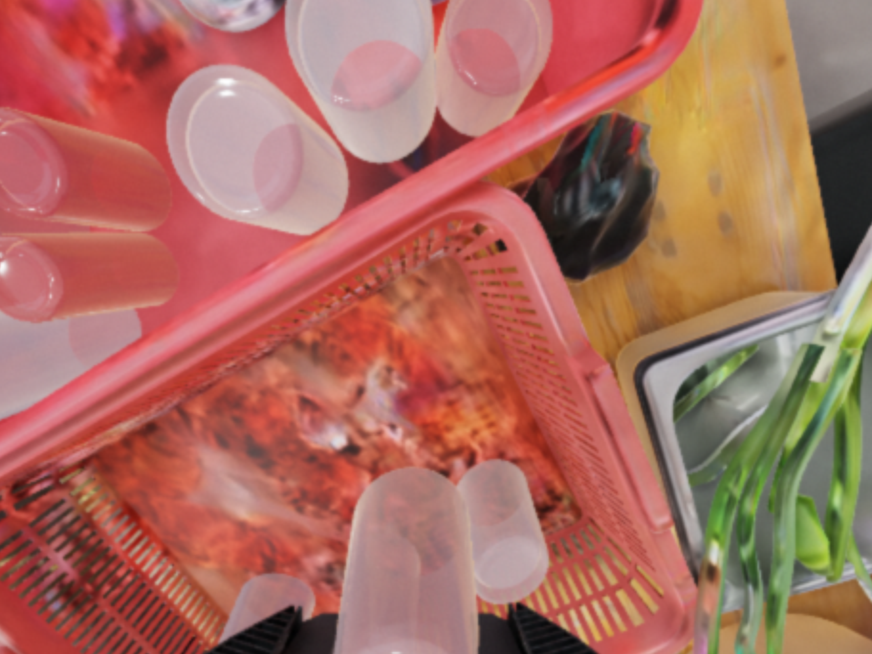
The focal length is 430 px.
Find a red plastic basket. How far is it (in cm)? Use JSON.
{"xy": [289, 459], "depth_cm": 33.7}
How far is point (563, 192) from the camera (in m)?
0.199
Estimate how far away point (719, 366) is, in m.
0.314
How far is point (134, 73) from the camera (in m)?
0.252
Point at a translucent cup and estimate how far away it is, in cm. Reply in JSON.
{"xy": [404, 624], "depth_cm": 12.7}
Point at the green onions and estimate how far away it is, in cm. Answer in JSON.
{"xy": [765, 448], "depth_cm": 23.5}
